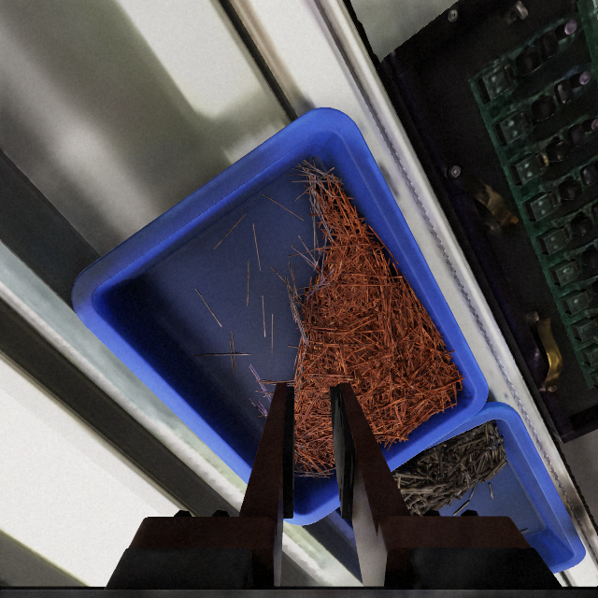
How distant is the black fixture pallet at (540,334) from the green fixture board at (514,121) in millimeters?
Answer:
About 157 mm
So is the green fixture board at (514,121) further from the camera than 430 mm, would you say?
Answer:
No
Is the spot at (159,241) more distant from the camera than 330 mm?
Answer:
No
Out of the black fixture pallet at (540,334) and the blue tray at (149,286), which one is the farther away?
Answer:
The black fixture pallet
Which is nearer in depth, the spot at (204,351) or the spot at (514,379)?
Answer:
The spot at (204,351)
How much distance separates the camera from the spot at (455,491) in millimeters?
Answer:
About 247 mm
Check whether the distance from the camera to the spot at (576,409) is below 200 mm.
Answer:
No
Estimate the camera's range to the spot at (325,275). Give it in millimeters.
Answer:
About 203 mm
